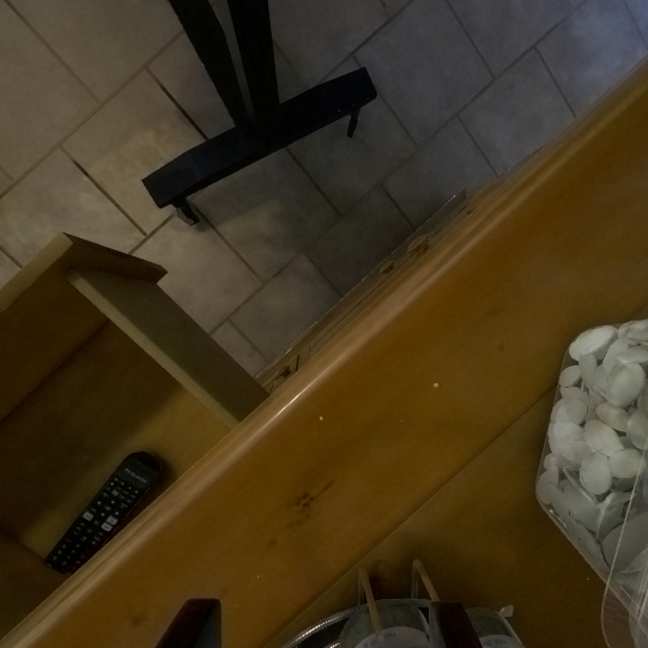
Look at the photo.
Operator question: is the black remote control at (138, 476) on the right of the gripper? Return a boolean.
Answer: false
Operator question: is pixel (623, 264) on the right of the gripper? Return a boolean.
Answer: true
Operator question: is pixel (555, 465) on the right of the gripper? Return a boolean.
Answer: true
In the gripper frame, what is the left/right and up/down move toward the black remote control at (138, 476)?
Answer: 23.3 cm left, 7.8 cm down
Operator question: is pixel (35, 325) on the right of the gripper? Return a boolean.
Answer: false
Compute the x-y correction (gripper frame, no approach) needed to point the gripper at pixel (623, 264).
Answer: 13.8 cm right, 10.6 cm up
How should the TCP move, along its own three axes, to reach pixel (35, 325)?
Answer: 25.4 cm left, 8.6 cm up, 19.3 cm forward
